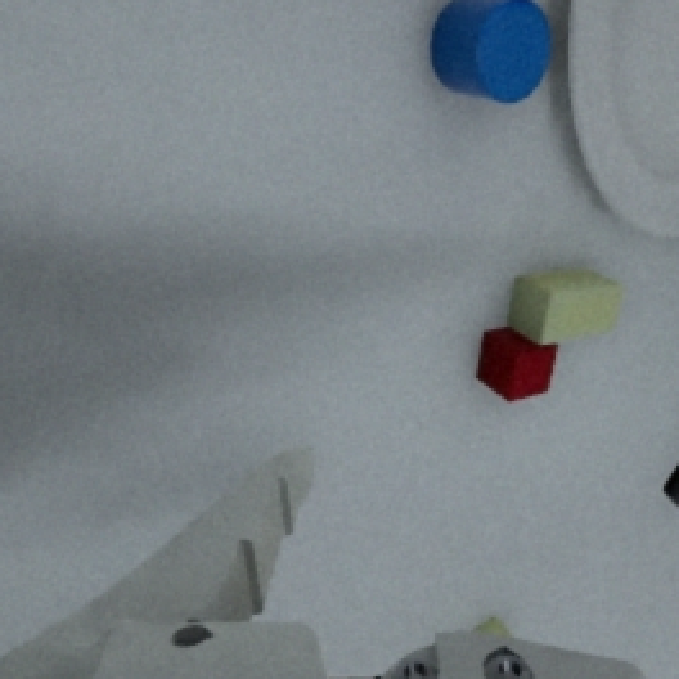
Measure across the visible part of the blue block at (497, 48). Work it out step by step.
Actual span: about 3.3 cm
Opposite edges: (429, 48), (550, 48)
Span in the image = 550 - 429 = 121 px
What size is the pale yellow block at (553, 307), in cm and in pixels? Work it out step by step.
Actual span: about 4.3 cm
Opposite edges: (509, 307), (619, 307)
Span in the image = 619 - 509 = 110 px
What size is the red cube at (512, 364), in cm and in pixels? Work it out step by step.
Actual span: about 2.8 cm
Opposite edges: (478, 357), (552, 373)
Span in the image = sqrt((552 - 478)^2 + (373 - 357)^2) = 76 px
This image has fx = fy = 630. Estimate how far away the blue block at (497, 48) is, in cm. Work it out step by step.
Distance = focal length * actual span / span in the image = 630 * 3.3 / 121 = 17.2 cm
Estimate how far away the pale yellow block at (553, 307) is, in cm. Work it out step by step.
Distance = focal length * actual span / span in the image = 630 * 4.3 / 110 = 24.6 cm
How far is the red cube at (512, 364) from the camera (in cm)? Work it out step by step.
Distance = focal length * actual span / span in the image = 630 * 2.8 / 76 = 23.2 cm
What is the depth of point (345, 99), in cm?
16.8
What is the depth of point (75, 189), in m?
0.142
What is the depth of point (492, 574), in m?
0.311
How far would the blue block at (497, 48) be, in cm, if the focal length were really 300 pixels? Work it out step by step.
Distance = focal length * actual span / span in the image = 300 * 3.3 / 121 = 8.2 cm
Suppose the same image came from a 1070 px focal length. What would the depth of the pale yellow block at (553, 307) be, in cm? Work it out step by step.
Distance = focal length * actual span / span in the image = 1070 * 4.3 / 110 = 41.8 cm
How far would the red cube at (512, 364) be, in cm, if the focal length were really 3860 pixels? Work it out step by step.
Distance = focal length * actual span / span in the image = 3860 * 2.8 / 76 = 142.2 cm
